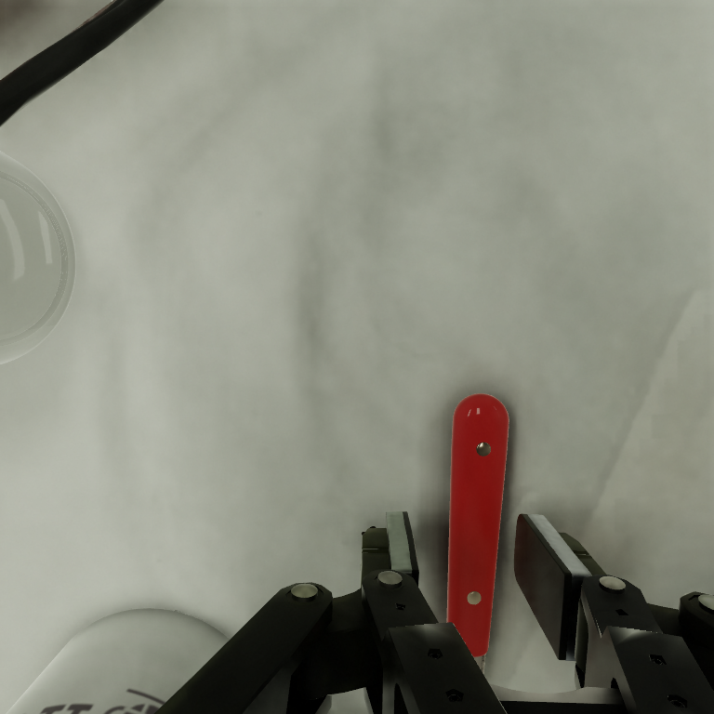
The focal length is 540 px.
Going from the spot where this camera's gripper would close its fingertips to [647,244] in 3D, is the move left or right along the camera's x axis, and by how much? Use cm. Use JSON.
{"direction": "right", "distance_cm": 6.0}

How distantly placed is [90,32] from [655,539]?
209mm

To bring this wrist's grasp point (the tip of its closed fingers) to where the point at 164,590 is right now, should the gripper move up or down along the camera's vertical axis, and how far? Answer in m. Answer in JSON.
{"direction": "down", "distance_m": 0.025}

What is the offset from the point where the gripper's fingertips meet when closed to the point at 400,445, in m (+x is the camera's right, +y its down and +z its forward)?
(-0.017, -0.027, 0.017)

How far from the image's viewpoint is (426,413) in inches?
7.02

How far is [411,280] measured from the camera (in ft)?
0.57

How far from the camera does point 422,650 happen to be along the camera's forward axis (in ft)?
0.29

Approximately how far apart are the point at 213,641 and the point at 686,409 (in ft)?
0.58

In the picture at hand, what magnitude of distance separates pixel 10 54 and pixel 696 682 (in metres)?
0.23

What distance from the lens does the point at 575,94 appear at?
0.17 meters

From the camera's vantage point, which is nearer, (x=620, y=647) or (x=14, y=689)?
(x=620, y=647)

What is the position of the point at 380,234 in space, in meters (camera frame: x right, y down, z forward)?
(0.008, -0.039, 0.172)

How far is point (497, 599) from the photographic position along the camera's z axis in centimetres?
18.5

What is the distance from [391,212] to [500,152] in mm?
38

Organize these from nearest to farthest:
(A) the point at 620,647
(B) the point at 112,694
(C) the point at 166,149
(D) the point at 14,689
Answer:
(A) the point at 620,647, (B) the point at 112,694, (C) the point at 166,149, (D) the point at 14,689

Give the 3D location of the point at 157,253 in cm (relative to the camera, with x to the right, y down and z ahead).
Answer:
(-6.5, -3.4, 17.5)

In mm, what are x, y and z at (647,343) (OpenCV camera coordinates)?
(94, -4, 173)

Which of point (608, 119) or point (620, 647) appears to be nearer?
point (620, 647)

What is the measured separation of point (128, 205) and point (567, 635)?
174mm

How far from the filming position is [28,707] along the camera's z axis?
5.85 inches

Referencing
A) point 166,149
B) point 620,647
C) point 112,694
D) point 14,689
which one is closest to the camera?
point 620,647

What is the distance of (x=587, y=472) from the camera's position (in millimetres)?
179

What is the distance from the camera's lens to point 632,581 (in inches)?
7.21

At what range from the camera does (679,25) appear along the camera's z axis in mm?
162

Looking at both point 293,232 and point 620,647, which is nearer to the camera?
point 620,647

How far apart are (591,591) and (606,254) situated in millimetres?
104

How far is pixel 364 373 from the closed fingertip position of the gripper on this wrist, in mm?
61
